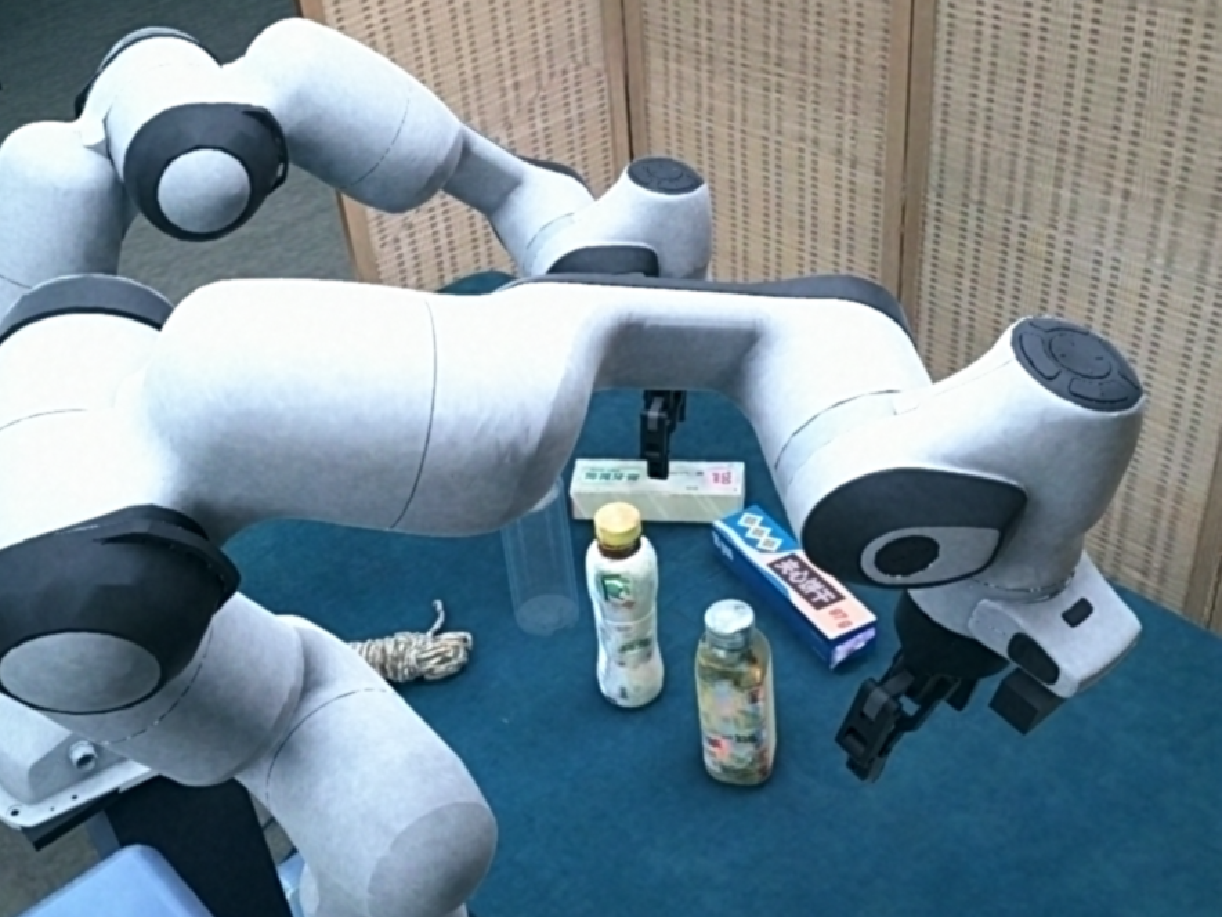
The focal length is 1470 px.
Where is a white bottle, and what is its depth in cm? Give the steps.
Location: (632, 582)
Edges: (596, 621), (656, 616)
Apparent size = √((656 − 596)² + (621 − 616)²) = 60 px
True size ≈ 5.6 cm
Distance from the camera = focal length × true size ÷ apparent size = 1470 × 5.6 ÷ 60 = 137.2 cm
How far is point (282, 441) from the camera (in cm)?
61.1
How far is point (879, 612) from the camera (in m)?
1.475
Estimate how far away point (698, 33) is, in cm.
202.0
